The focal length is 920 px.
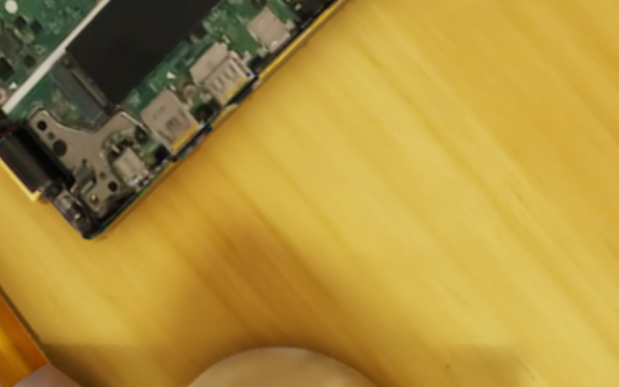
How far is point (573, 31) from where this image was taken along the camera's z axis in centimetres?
25.3

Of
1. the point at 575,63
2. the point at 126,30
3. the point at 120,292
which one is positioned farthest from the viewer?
the point at 120,292

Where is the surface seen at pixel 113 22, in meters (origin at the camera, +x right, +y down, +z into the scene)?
(-0.056, -0.049, 0.275)

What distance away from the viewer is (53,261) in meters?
0.309

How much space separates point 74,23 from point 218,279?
8.8 cm

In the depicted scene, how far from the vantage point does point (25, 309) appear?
0.315m

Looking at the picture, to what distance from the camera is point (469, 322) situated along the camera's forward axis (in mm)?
274

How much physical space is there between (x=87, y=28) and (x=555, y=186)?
144 millimetres

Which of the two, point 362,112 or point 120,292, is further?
point 120,292

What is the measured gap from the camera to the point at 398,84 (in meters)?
0.268

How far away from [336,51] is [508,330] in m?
0.097

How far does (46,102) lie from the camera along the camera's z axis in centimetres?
28.6

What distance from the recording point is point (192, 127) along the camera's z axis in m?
0.272

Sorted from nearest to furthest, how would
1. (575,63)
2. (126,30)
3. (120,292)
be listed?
(575,63), (126,30), (120,292)

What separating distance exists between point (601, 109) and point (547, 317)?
0.206 ft

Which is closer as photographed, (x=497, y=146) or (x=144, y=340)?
(x=497, y=146)

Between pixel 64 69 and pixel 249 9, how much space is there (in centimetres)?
6.0

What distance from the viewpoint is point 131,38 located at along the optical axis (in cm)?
27.4

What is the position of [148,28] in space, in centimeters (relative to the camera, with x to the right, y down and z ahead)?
(-4.6, -4.7, 27.2)

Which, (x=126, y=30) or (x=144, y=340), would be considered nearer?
(x=126, y=30)

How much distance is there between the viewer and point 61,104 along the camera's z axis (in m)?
0.285

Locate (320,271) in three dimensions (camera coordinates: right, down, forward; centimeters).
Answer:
(0.3, 2.4, 28.5)

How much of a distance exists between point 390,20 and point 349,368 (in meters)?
0.106
